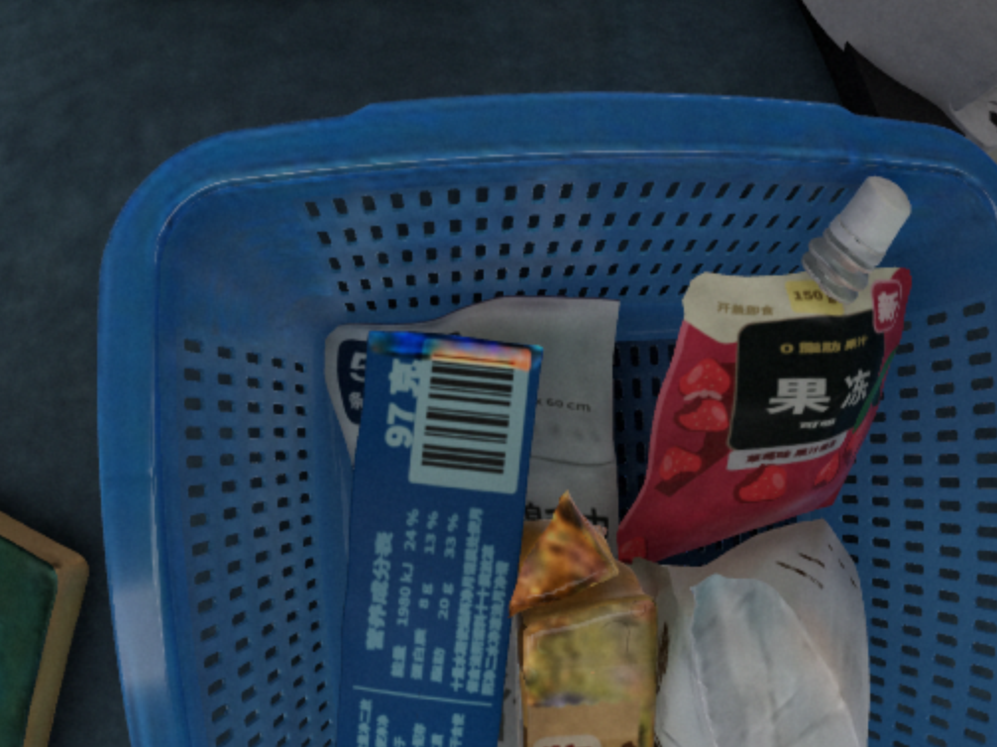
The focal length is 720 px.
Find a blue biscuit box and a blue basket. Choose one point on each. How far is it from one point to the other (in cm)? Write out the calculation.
Blue biscuit box: pixel (419, 399), depth ≈ 19.3 cm
Blue basket: pixel (207, 270), depth ≈ 18.4 cm
Difference in the image plane ≈ 6.7 cm
Depth difference = 19.3 − 18.4 = 0.9 cm
Straight-line distance = √(difference in the image plane² + depth difference²) = √(6.7² + 0.9²) = 6.8 cm
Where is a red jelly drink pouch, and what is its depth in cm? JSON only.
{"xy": [754, 385], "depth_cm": 20.0}
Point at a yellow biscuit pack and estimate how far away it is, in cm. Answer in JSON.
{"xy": [581, 642], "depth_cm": 18.0}
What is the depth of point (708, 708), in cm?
14.0
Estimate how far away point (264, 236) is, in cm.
19.0
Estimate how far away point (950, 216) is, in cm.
18.3
